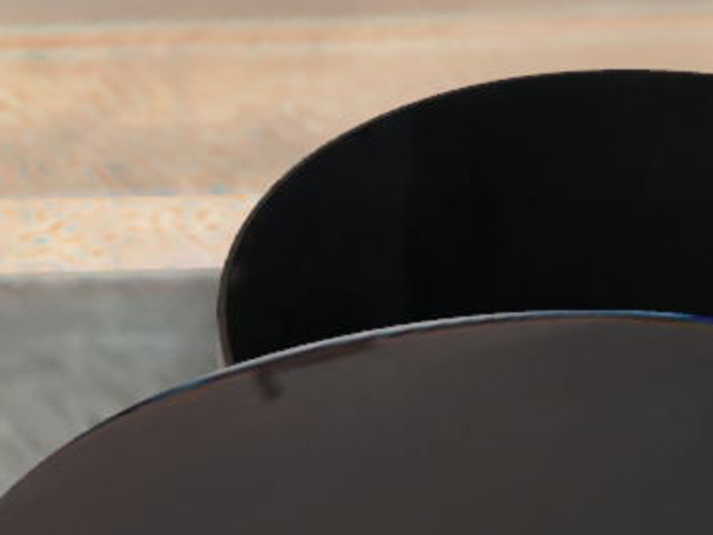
What is the depth value of the spot at pixel (x=699, y=491)? (Unit: mm)
It's roughly 629 mm from the lens.
Estimate depth: the spot at pixel (x=289, y=286). (Unit: mm)
The spot at pixel (x=289, y=286) sits about 795 mm away.
What's the depth of the spot at pixel (x=452, y=123) in this frame? (Unit: mm)
Approximately 802 mm.
Can you tell how far the spot at pixel (x=446, y=107) is from the camera? (Unit: mm)
That's 799 mm.
Checking: how far is the spot at pixel (x=595, y=280) from my camera right now? (Unit: mm)
The camera is 836 mm from the spot at pixel (x=595, y=280).
Estimate the camera's range to the spot at pixel (x=374, y=305). (Unit: mm)
About 820 mm.
please estimate depth for the spot at pixel (x=519, y=303)
(Unit: mm)
About 837 mm.
What's the as-the-crow-flies distance from the spot at pixel (x=446, y=107) to the spot at pixel (x=289, y=286)? (Unit: mm)
Roughly 46 mm in a straight line.
